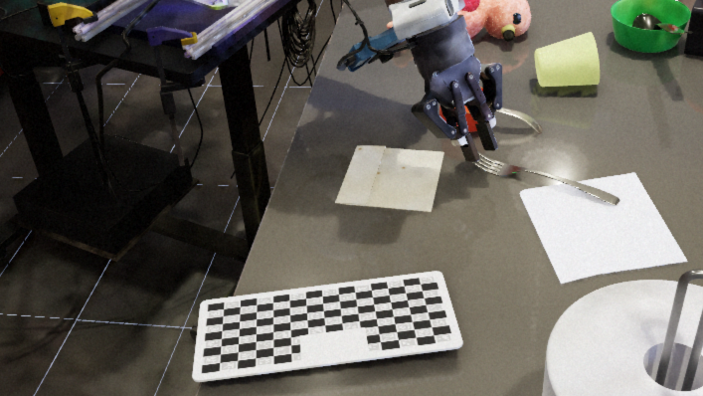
Operator: Quick one: depth of the silver utensil at (x=608, y=197)? Give it in feet. Just the number.
Robot: 3.4
Operator: Using depth, how far is the yellow-green cup at (x=581, y=71) from the spot at pixel (x=347, y=192)? Give it in feet. Just the number.
Robot: 1.3
Operator: i need the depth for the cream folded sheet at (x=400, y=181)
Give it in feet. Just the number.
Robot: 3.6
Operator: Tell me how far into the scene the yellow-green cup at (x=581, y=71) sits, measured from the camera. Give it in feet. Just the number.
Robot: 3.9
Operator: Could you estimate how far the small green bowl at (x=634, y=6) is from the camera? Give it in feet. Just the number.
Robot: 4.4
Operator: What is the distance between the silver utensil at (x=608, y=197) and the small green bowl at (x=634, y=6), measured point to point? Give it in feet. Just the number.
Robot: 1.6
Operator: how far away is the checkerboard sheet at (x=311, y=314) from the camera in this shot
Give it in feet. Just the number.
Robot: 2.9
